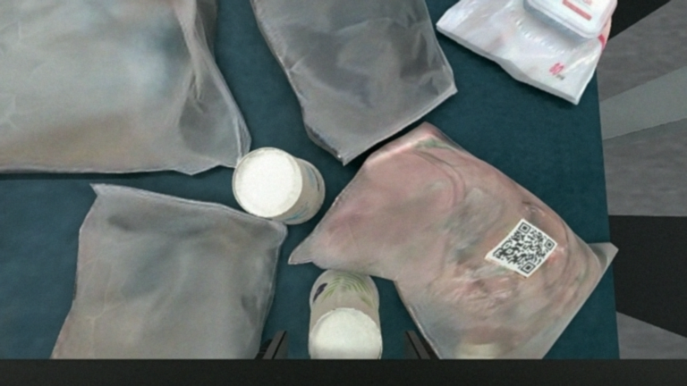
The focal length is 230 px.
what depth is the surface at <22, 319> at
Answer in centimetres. approx. 23.8 centimetres
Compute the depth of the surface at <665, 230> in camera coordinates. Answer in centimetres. approx. 28.0 centimetres
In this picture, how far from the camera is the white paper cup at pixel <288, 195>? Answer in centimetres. approx. 17.0 centimetres
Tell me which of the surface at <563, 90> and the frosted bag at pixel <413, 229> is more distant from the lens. the surface at <563, 90>
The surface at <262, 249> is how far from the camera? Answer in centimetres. approx. 22.5 centimetres
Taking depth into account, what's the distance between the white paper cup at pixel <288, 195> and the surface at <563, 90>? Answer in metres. approx. 0.303 metres
